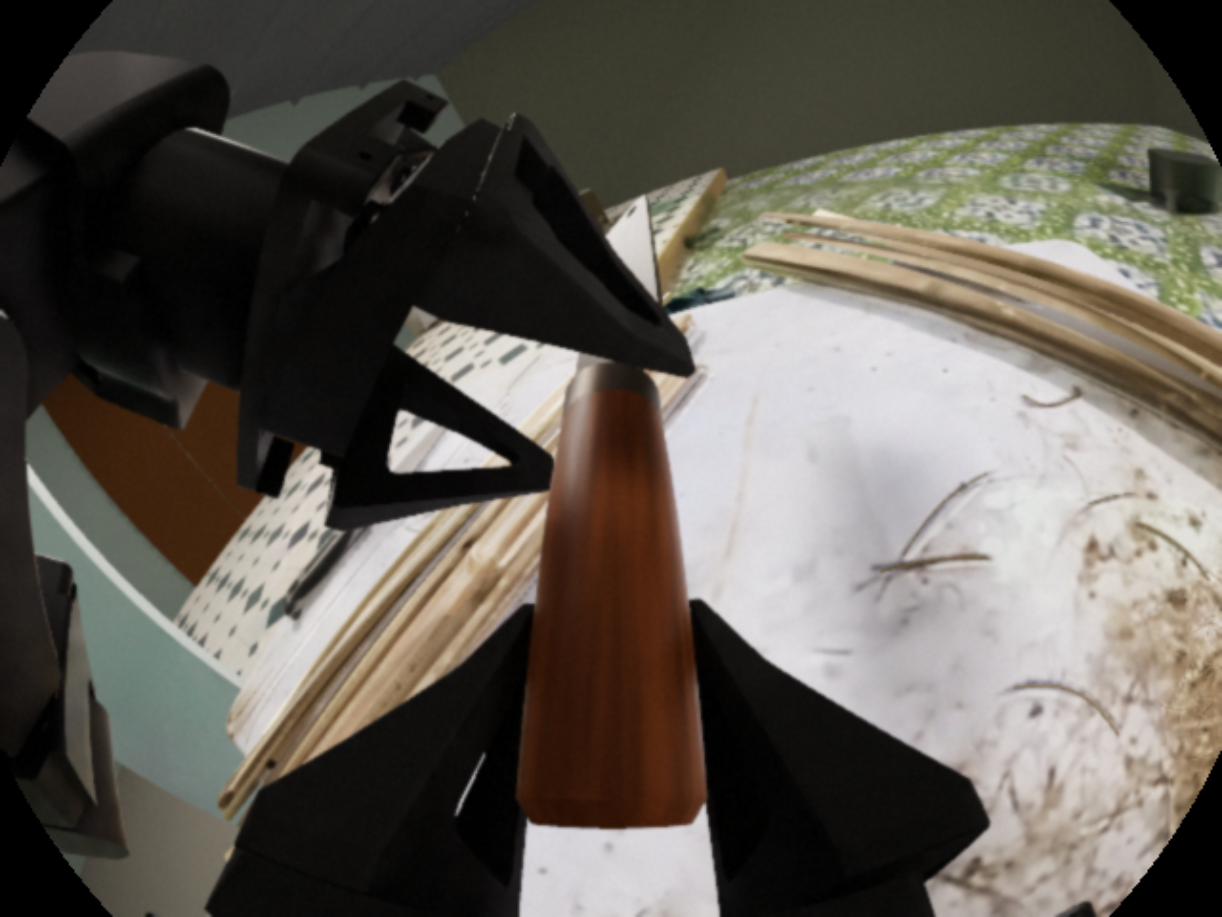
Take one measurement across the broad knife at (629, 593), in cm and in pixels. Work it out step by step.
True size: about 3.2 cm
Endpoints: (536, 587), (688, 598)
Size in pixels = sqrt((688 - 536)^2 + (598 - 587)^2) = 152 px
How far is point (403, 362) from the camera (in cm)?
15.0
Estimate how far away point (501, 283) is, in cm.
6.7
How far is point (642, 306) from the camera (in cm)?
11.7
